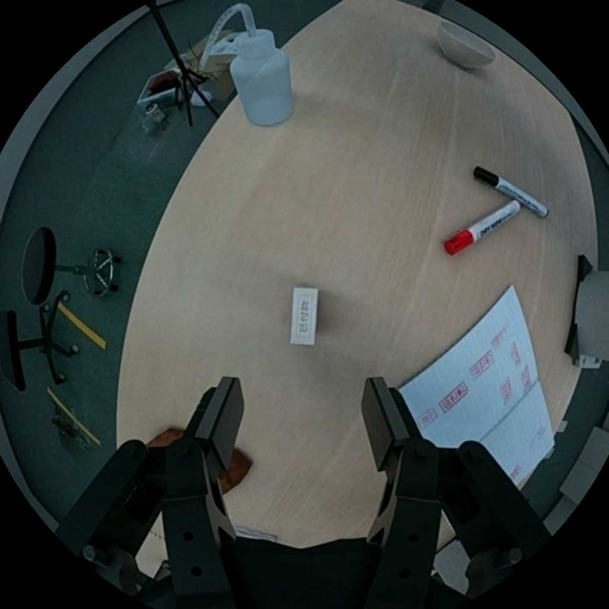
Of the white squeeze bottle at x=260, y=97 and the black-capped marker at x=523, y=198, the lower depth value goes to the white squeeze bottle.
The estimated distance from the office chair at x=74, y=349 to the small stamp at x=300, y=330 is 166.0 centimetres.
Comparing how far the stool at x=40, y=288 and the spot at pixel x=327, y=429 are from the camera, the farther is the stool at x=40, y=288.
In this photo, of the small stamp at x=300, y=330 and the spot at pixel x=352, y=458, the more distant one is the spot at pixel x=352, y=458.
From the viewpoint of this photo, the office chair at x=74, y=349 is 93.6 centimetres away.
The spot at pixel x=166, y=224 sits 20.6 centimetres from the camera.
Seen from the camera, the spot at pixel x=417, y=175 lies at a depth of 19.9 centimetres.
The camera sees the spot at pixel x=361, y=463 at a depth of 20.8 centimetres.
